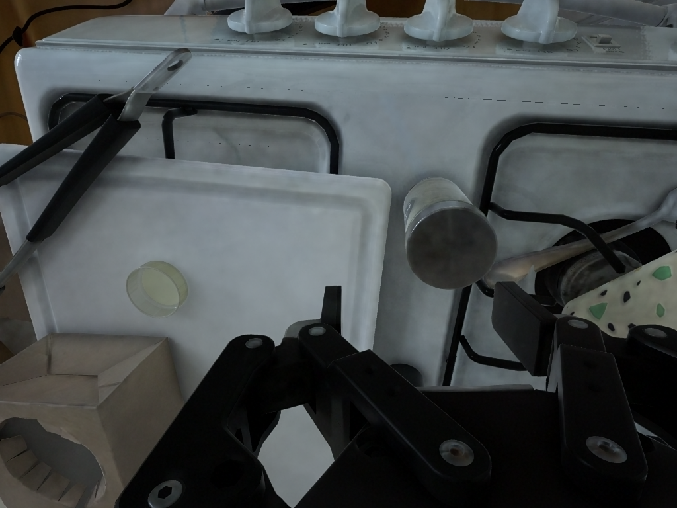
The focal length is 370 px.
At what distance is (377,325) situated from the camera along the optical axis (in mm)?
314

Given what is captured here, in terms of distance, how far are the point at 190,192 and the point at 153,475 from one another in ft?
0.695

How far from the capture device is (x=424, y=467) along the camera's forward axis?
62 millimetres

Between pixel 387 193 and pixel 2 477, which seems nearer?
pixel 387 193

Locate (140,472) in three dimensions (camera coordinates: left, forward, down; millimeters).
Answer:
(36, 66, 39)

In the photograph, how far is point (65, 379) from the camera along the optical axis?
26.5 cm

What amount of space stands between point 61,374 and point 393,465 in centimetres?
29.7

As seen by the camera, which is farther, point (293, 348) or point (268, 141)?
point (268, 141)

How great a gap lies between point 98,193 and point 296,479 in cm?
29.1

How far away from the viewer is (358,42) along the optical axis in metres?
0.277

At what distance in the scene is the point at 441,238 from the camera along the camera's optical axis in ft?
0.597

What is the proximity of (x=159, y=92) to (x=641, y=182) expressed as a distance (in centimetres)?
35.8

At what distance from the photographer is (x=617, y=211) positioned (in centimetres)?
27.5

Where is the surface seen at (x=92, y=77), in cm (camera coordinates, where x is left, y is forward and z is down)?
(18.1, 27.0, -13.0)

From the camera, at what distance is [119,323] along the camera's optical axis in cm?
29.7

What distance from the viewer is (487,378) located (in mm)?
347

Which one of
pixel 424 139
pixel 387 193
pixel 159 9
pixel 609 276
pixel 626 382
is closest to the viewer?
pixel 626 382
